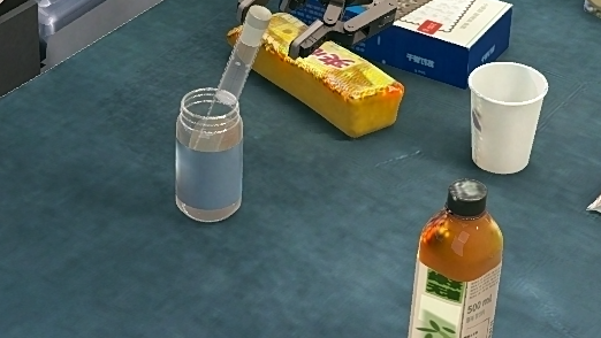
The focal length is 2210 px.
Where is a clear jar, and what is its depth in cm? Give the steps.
Position in the image: (202, 192)
Edge pixels: (208, 221), (210, 88)
Size in the image = sqrt((210 - 208)^2 + (221 - 88)^2) = 133 px
True size: about 11.8 cm
Depth = focal length * true size / size in the image = 2210 * 11.8 / 133 = 196.1 cm
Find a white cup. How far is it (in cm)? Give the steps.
Position in the image: (495, 122)
Edge pixels: (508, 62), (508, 173)
Size in the image = 173 - 62 = 111 px
True size: about 10.5 cm
Depth = focal length * true size / size in the image = 2210 * 10.5 / 111 = 209.1 cm
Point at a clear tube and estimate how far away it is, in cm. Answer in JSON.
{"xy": [242, 66], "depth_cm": 189.4}
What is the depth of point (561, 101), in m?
2.182
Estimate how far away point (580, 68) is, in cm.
223.6
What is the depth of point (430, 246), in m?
1.720
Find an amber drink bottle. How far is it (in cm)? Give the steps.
Position in the image: (450, 307)
Edge pixels: (413, 293), (496, 302)
Size in the image = sqrt((496 - 413)^2 + (302 - 293)^2) = 83 px
True size: about 6.7 cm
Depth = focal length * true size / size in the image = 2210 * 6.7 / 83 = 178.4 cm
